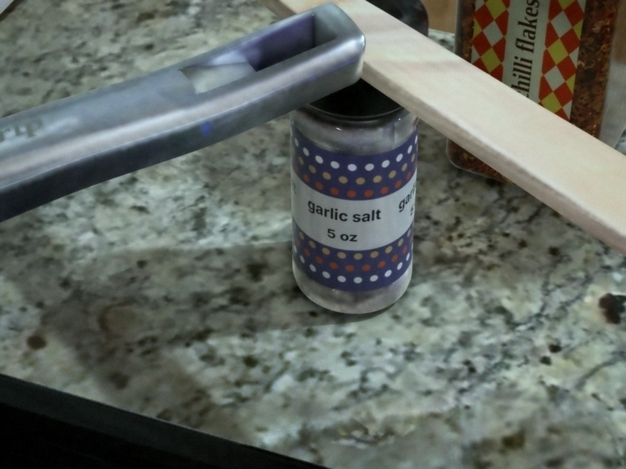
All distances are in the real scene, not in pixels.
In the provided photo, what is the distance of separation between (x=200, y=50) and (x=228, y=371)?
7.12 inches

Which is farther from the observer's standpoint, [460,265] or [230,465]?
[460,265]

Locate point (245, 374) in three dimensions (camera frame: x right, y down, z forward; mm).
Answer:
(-22, 47, 486)

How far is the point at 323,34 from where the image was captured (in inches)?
13.01

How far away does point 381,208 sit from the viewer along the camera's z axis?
0.469 m

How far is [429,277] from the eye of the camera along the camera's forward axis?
0.518 meters

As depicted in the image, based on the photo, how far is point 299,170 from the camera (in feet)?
1.541

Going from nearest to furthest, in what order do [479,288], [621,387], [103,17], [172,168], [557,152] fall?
1. [557,152]
2. [621,387]
3. [479,288]
4. [172,168]
5. [103,17]

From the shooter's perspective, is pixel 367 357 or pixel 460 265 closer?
pixel 367 357

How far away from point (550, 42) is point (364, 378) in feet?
0.430

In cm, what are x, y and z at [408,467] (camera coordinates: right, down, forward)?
(3.0, 7.3, 45.7)

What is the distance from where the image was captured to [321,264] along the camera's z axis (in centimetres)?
48.9

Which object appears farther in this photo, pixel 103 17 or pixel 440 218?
pixel 103 17

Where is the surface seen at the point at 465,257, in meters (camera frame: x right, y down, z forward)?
(0.055, 0.008, 0.525)

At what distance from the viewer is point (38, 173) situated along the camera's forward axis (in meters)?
0.301

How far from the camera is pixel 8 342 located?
1.629 ft

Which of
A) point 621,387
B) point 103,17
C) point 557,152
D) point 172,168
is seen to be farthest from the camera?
point 103,17

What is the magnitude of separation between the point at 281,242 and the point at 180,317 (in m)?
0.051

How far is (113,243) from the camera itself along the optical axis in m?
0.532

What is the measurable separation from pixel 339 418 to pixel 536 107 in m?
0.134

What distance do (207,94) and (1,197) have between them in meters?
0.050

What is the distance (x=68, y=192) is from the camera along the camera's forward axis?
1.015ft

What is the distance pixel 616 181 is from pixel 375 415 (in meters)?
0.140
